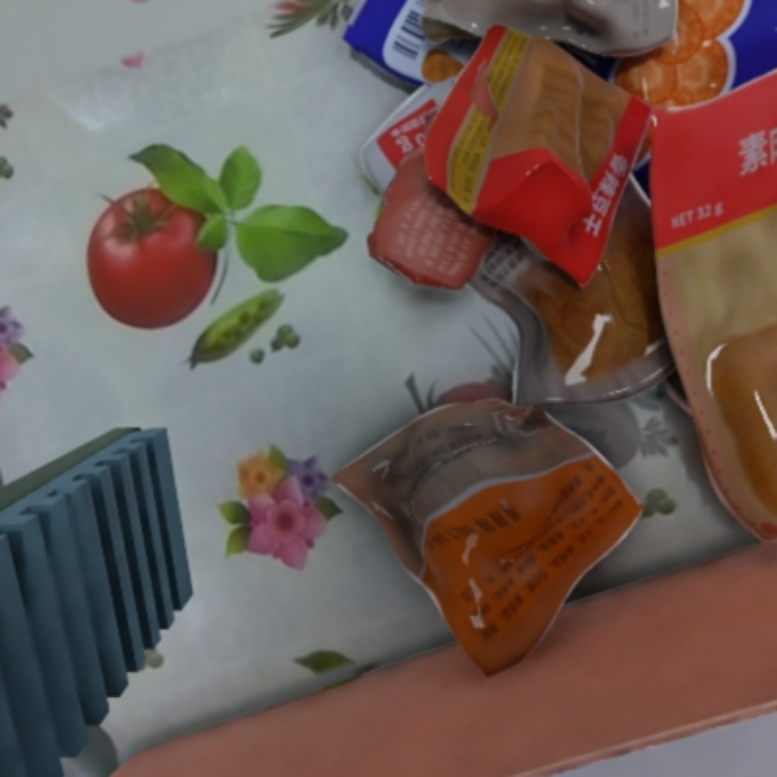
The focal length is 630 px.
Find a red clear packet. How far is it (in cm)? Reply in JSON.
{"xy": [750, 212], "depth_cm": 20.9}
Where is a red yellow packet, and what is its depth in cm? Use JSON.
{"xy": [554, 138], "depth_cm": 19.9}
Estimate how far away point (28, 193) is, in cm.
30.1
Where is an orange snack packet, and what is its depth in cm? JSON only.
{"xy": [513, 533], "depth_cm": 23.1}
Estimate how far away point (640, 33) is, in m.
0.218
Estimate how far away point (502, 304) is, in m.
0.266
